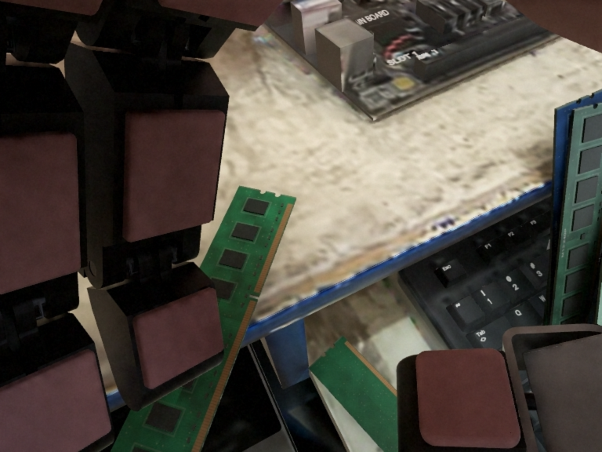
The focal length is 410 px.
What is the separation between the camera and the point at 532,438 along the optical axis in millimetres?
86

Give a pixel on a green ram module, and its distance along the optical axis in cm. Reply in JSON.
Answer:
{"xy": [352, 367], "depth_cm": 25.5}

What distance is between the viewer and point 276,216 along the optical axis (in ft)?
0.641

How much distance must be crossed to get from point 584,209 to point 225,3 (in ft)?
0.674

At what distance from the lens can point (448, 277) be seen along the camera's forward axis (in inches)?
10.21

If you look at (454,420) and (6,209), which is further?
(454,420)

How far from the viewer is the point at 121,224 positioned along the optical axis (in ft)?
0.298

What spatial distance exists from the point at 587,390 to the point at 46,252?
0.376ft

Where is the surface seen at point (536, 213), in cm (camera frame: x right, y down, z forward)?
(16.6, -0.9, 29.0)

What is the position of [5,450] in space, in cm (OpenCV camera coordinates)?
(-5.6, 4.3, 7.9)

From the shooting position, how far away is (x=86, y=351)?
9.0 centimetres

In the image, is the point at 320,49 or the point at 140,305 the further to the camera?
the point at 320,49

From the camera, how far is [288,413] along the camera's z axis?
0.589m

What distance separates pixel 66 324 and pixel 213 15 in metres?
0.074

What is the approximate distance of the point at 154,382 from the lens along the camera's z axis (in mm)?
101

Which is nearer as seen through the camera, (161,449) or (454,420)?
(454,420)

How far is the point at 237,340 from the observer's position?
0.533 ft

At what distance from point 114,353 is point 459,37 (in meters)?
0.269
